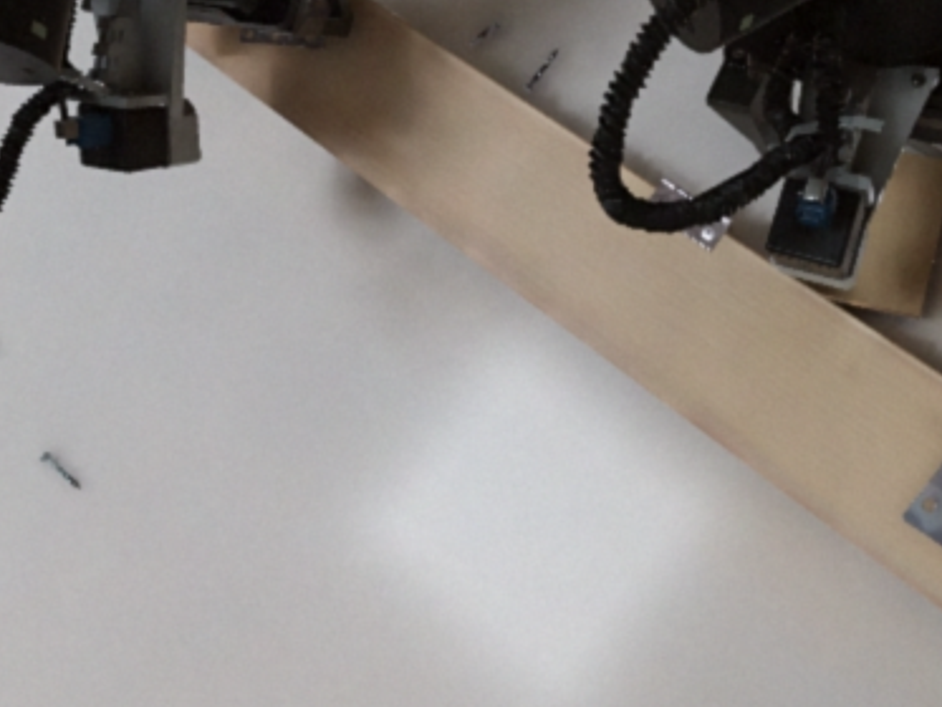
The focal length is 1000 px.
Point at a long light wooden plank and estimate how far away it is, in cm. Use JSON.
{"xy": [521, 170], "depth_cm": 49.6}
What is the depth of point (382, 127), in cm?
52.2
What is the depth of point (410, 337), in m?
0.56
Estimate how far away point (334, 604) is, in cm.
53.8
